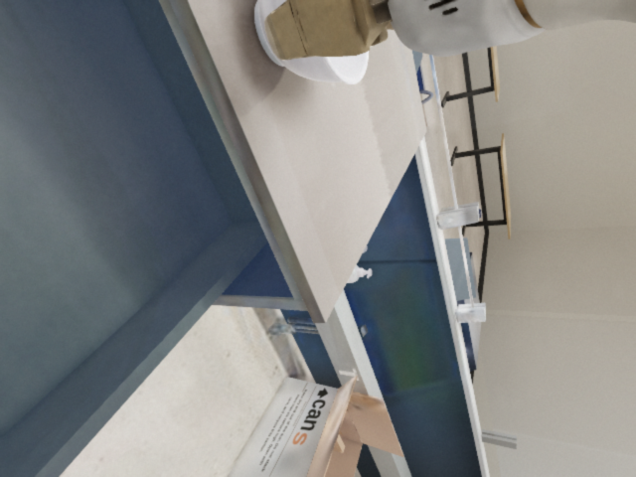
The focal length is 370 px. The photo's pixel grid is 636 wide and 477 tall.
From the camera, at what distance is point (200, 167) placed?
57.2cm

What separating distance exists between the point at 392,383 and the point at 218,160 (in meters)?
1.318

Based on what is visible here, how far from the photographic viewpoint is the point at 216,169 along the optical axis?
0.573m

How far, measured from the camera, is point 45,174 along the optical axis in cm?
38.9

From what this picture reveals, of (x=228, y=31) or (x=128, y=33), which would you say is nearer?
(x=228, y=31)

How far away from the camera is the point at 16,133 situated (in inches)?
14.51

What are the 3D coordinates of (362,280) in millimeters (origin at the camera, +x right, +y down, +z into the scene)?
(155, 148, 1289)

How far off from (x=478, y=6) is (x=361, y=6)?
0.193 feet

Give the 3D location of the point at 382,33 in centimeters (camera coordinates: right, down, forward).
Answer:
(3.8, -12.1, 21.6)

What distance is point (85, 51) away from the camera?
431 millimetres

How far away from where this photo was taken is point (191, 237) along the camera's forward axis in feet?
1.808

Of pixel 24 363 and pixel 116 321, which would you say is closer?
pixel 24 363

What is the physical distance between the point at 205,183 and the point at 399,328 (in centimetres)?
99.5

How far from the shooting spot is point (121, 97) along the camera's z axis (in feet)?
1.531

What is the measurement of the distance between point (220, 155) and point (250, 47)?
0.248 meters

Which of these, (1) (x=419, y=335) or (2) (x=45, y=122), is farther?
(1) (x=419, y=335)

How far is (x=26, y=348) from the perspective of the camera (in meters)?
0.367

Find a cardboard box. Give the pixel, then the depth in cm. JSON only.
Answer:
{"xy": [301, 440], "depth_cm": 139.7}
